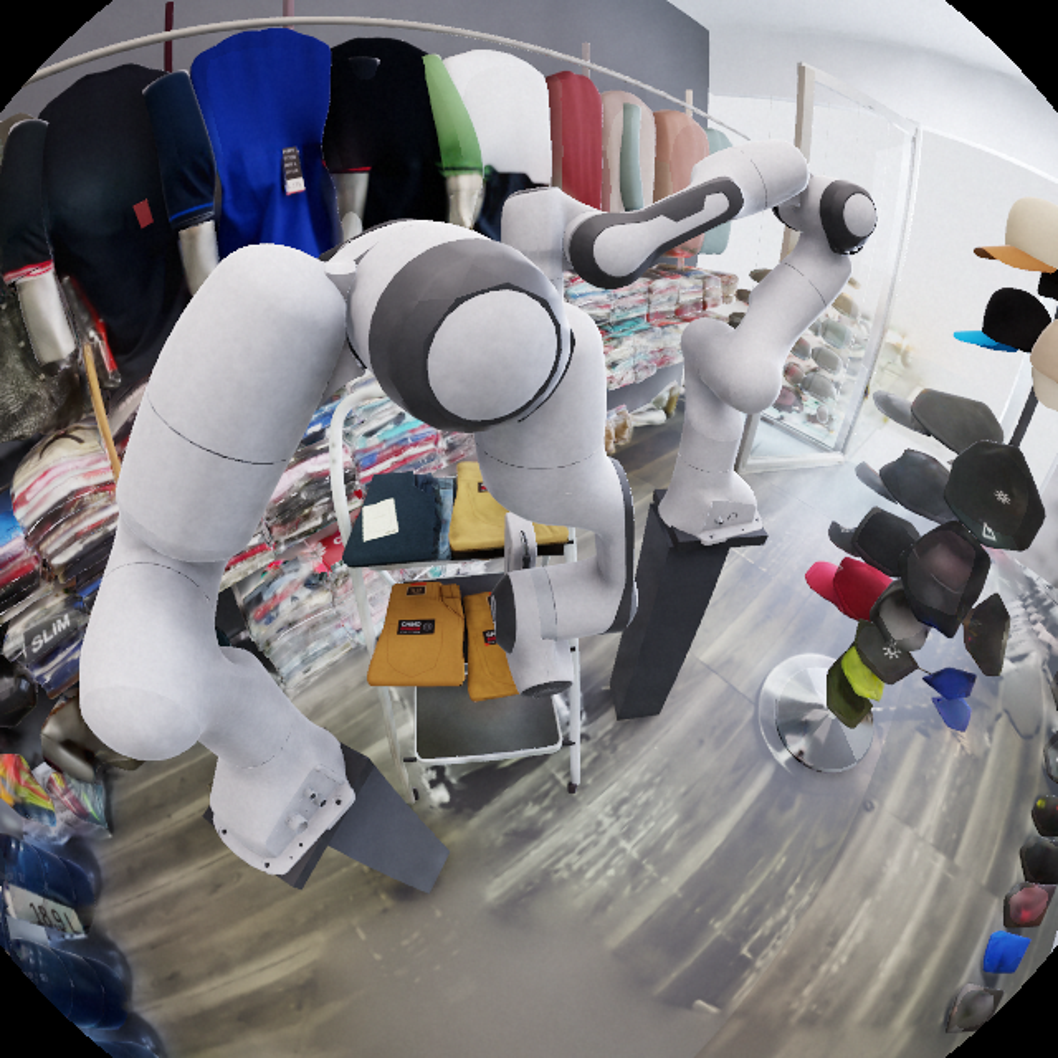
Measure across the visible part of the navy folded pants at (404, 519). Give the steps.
Actual size: about 17.0 cm
Edges: (355, 519), (441, 519)
Apparent size = 441 - 355 = 86 px
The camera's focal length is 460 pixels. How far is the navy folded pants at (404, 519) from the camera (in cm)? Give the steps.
Distance = focal length * actual size / apparent size = 460 * 17.0 / 86 = 90.9 cm
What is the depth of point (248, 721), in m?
0.35
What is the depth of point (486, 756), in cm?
105.9
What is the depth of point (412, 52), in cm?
68.6
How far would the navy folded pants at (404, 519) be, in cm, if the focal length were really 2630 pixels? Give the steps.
Distance = focal length * actual size / apparent size = 2630 * 17.0 / 86 = 519.9 cm
